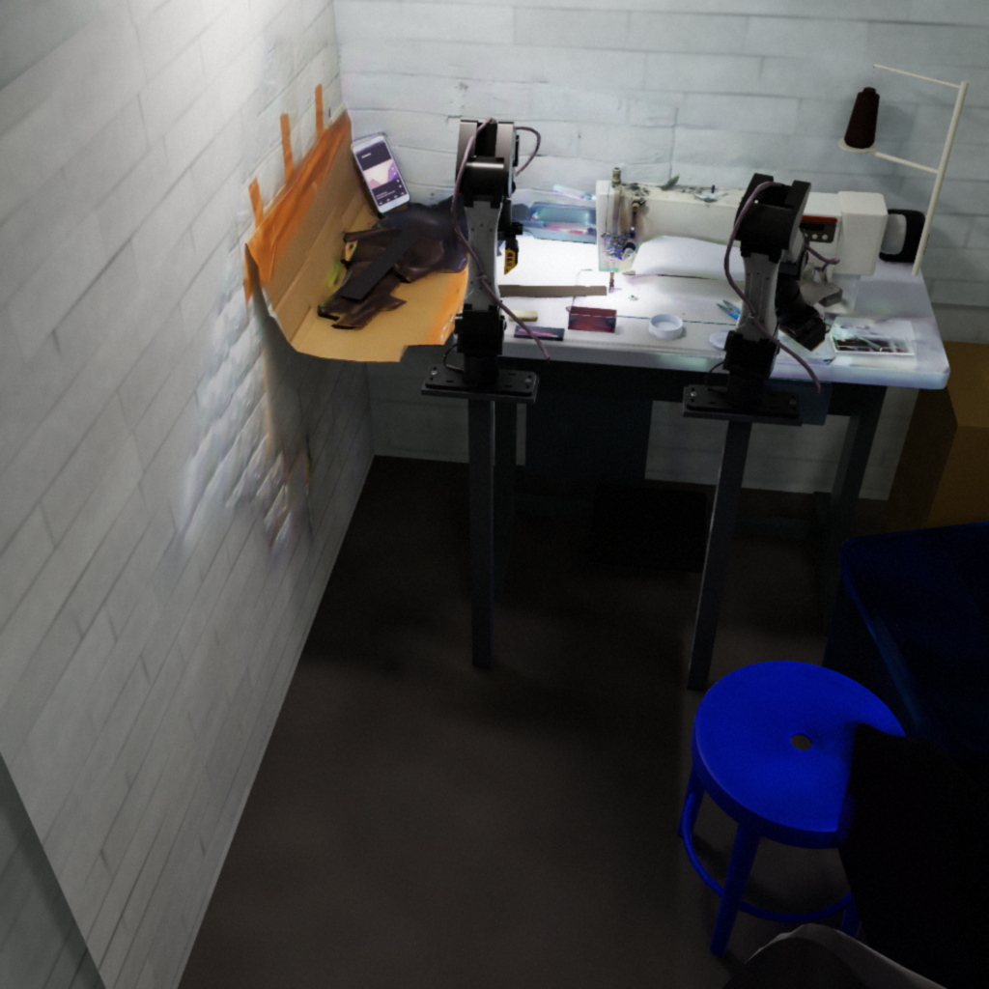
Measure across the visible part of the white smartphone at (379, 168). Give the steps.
True size: about 15.8 cm
Edge pixels: (367, 141), (396, 207)
Size in pixels = sqrt((396 - 367)^2 + (207 - 141)^2) = 72 px
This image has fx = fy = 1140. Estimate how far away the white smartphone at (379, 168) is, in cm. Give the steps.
Distance = focal length * true size / size in pixels = 1140 * 15.8 / 72 = 250.2 cm
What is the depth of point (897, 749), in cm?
185.3
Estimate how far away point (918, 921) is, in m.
1.655
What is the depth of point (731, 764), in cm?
185.9
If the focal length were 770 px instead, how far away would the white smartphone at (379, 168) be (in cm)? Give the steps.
Distance = focal length * true size / size in pixels = 770 * 15.8 / 72 = 169.0 cm
